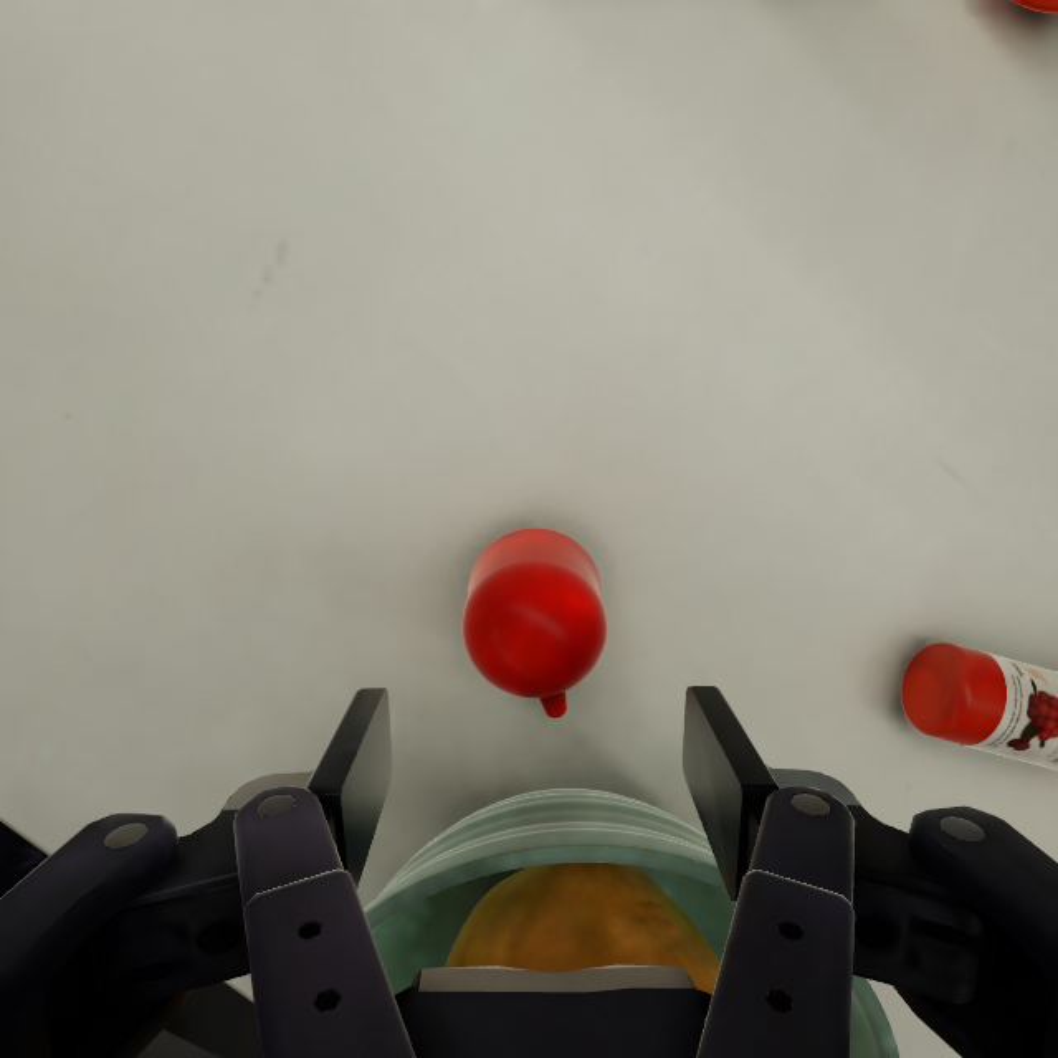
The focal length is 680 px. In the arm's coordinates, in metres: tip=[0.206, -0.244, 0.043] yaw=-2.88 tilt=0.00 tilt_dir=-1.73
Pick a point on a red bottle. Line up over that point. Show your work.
Red bottle: pixel (1015, 711)
Spot straight below the gripper: (537, 673)
Gap right in the image: about 0.149 m
Gap up in the image: about -0.026 m
Image right, in the arm's axes = (cos(yaw), sin(yaw)) = (cos(-2.88), sin(-2.88)) = (-0.966, -0.259)
Image up, in the arm's axes = (-sin(yaw), cos(yaw)) = (0.259, -0.966)
Move = gap right * image right + gap up * image up = 0.149 * (-0.966, -0.259) + (-0.026) * (0.259, -0.966) = (-0.151, -0.013) m
Goal = tip + move = (0.206, -0.244) + (-0.151, -0.013) = (0.055, -0.257) m
Distance to move = sqrt((-0.151)^2 + (-0.013)^2) = 0.152 m
Already lined up (within 0.02 m)? 0.152 >= 0.02, so no
